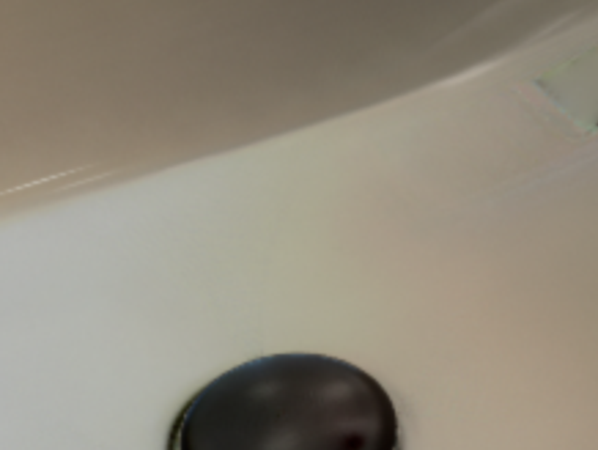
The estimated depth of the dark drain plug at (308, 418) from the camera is 14 in.
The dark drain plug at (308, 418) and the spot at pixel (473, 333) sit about 3 in from each other.
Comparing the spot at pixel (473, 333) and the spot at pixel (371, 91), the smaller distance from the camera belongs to the spot at pixel (473, 333).
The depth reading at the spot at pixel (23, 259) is 18 in.
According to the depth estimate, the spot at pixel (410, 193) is 18 in from the camera.
